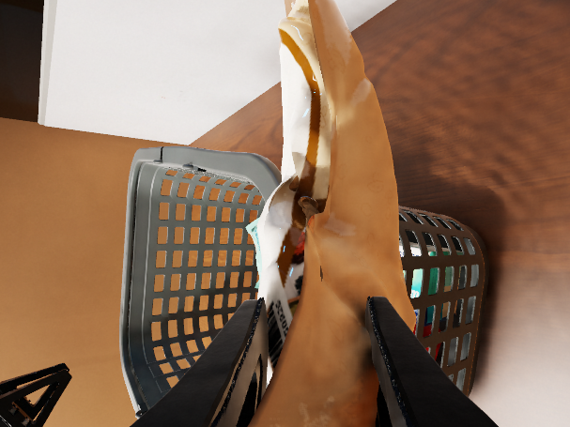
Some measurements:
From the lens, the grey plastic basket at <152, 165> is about 52.7 centimetres away.
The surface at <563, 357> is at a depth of 33.1 centimetres.
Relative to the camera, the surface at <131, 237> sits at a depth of 56.4 centimetres.
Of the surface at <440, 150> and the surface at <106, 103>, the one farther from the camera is the surface at <106, 103>.
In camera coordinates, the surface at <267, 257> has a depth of 10.6 centimetres.
